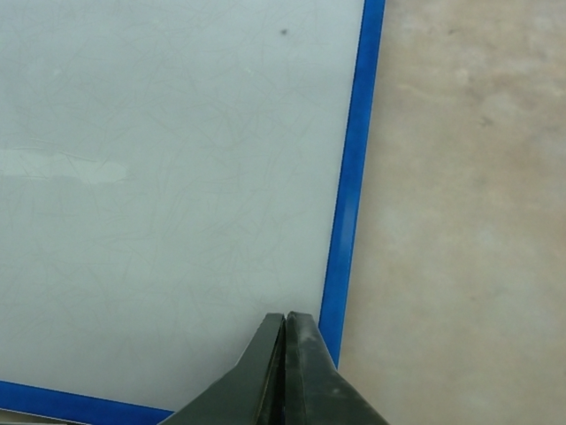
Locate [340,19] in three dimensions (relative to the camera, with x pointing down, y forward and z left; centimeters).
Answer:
(-5.5, 19.1, -1.7)

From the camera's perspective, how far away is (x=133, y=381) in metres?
0.153

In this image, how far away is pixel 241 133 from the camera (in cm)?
17.7

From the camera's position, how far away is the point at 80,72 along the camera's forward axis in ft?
0.607

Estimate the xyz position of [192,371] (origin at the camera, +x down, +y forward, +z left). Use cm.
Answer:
(3.7, 15.3, 2.1)

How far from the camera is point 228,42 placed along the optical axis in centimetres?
18.8

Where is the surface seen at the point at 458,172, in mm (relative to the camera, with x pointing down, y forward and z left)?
(-11, 177, -46)

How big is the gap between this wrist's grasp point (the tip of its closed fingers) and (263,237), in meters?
0.026

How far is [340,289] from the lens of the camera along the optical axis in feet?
0.521

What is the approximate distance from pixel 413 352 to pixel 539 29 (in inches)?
4.04

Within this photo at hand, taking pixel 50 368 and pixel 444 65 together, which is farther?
pixel 444 65

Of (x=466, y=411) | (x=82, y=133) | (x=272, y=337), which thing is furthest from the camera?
(x=82, y=133)

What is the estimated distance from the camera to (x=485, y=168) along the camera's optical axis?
0.177 meters

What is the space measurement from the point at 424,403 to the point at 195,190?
0.250 ft

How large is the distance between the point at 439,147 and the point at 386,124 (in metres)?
0.016

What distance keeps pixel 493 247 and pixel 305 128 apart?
57 mm

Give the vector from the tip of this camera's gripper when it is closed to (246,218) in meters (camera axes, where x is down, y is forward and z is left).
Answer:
(-0.020, 0.023, 0.010)

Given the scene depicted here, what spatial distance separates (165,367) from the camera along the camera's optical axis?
15.4 cm

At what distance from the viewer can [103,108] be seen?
180 millimetres

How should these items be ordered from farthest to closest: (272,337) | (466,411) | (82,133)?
(82,133)
(466,411)
(272,337)

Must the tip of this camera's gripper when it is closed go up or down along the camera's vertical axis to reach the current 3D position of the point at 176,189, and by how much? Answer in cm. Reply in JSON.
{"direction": "up", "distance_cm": 2.7}

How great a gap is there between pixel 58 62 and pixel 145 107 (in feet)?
0.098

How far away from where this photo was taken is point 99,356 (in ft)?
0.508

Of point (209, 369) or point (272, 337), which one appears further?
point (209, 369)

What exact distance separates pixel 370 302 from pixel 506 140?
59mm

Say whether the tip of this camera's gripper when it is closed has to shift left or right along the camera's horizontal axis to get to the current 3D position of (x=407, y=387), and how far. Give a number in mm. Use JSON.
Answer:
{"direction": "right", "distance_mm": 29}

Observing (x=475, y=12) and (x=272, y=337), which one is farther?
(x=475, y=12)
